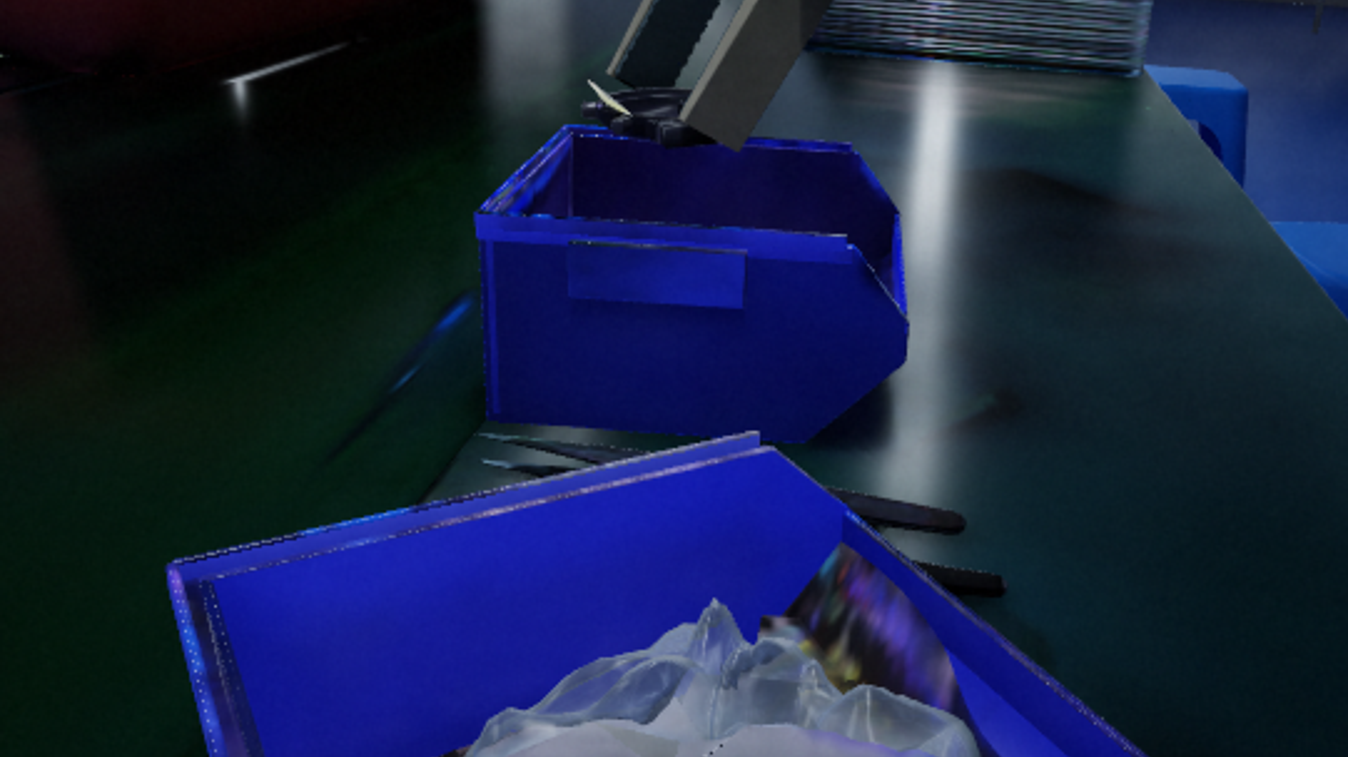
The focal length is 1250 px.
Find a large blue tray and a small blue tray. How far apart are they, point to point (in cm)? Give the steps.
Large blue tray: at (300, 661), depth ≈ 19.2 cm
Small blue tray: at (594, 312), depth ≈ 34.6 cm
Difference in the image plane ≈ 5.8 cm
Depth difference = 34.6 − 19.2 = 15.4 cm
Total distance = √(difference in the image plane² + depth difference²) = √(5.8² + 15.4²) = 16.5 cm
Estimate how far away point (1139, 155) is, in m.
0.719
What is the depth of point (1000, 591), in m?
0.289
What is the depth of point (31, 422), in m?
0.347
